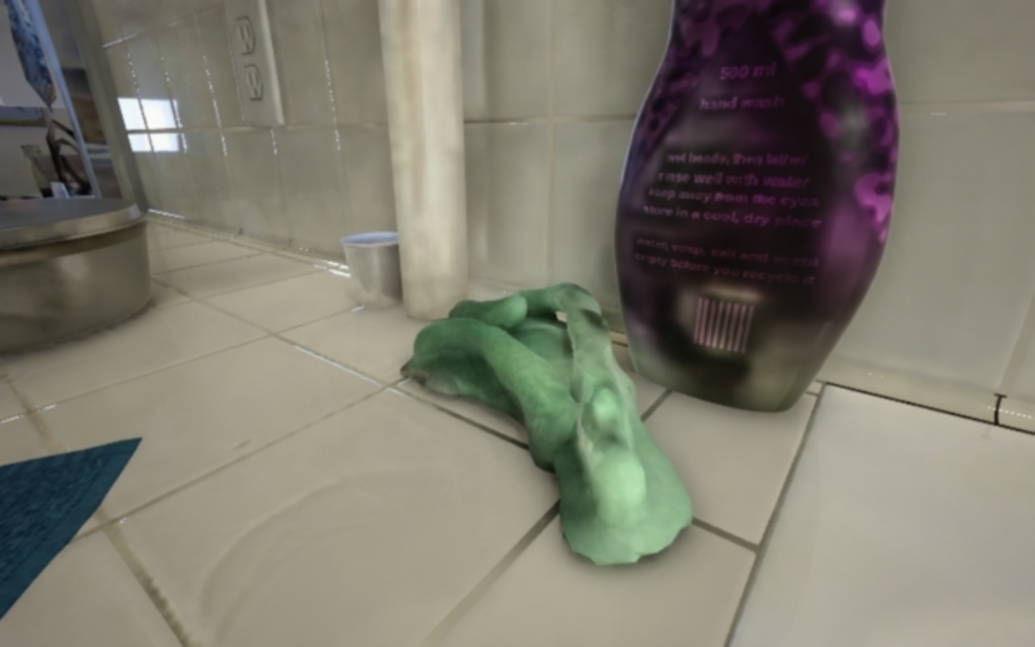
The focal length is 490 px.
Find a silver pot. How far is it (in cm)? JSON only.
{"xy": [85, 291], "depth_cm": 29.1}
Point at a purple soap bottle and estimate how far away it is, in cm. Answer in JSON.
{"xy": [764, 264], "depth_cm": 18.4}
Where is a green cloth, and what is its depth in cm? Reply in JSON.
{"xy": [466, 356], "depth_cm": 23.1}
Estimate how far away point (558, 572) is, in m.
0.135
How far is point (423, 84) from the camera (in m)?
0.266
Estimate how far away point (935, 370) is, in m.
0.216
